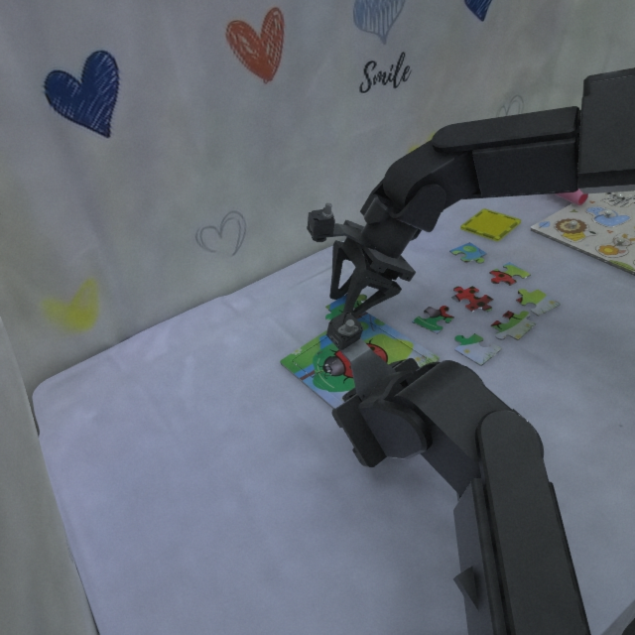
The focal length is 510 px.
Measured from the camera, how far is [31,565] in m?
0.312

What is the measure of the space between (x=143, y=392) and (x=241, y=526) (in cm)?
24.7

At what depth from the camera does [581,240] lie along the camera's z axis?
79.3cm

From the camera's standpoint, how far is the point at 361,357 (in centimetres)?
49.2

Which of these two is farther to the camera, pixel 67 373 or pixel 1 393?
pixel 67 373

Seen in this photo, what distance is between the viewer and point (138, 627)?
449 millimetres

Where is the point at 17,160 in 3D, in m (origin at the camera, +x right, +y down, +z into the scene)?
(-0.322, -0.169, 0.546)

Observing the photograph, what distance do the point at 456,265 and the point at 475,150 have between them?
267 millimetres

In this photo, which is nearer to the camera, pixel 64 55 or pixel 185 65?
pixel 64 55

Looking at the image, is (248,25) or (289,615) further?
(248,25)

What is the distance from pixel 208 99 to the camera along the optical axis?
0.639 meters

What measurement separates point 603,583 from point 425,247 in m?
0.539

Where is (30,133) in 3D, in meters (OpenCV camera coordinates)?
(-0.310, -0.198, 0.549)

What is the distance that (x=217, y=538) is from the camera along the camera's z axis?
502mm

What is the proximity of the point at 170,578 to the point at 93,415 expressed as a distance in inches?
10.06

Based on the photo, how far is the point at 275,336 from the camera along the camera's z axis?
72.0 centimetres

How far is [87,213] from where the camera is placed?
63.0 centimetres
